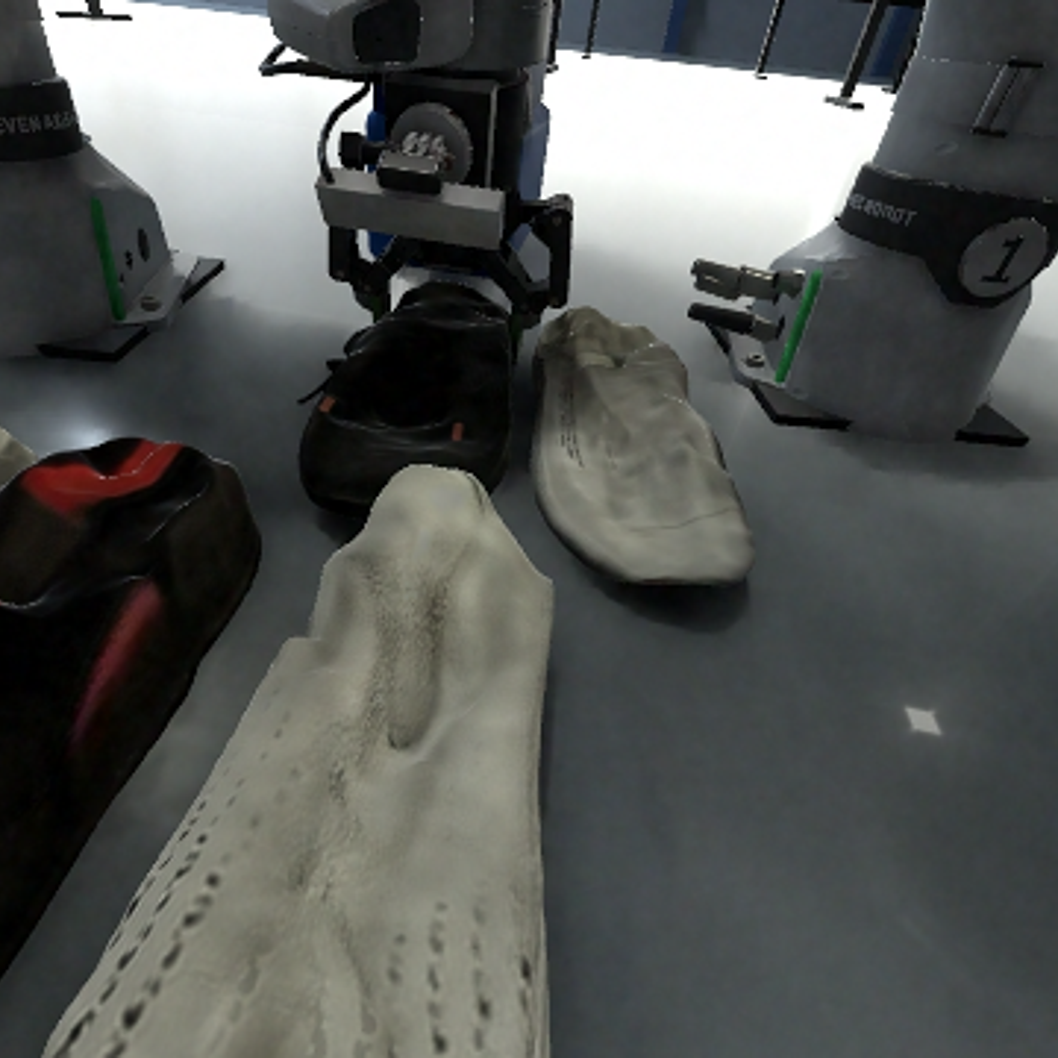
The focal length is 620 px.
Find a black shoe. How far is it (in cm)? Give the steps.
Location: (427, 415)
Opposite edges: (296, 399), (511, 399)
Size in pixels = 511 - 296 = 215 px
True size ≈ 13.2 cm
Depth = focal length × true size / size in pixels = 620 × 13.2 / 215 = 38.1 cm
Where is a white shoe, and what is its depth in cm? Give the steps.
Location: (633, 483)
Opposite edges: (532, 493), (708, 424)
Size in pixels = √((708 - 532)² + (493 - 424)²) = 189 px
True size ≈ 9.6 cm
Depth = focal length × true size / size in pixels = 620 × 9.6 / 189 = 31.5 cm
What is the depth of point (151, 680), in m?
0.20
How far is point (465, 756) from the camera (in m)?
0.17
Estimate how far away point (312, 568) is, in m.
0.27
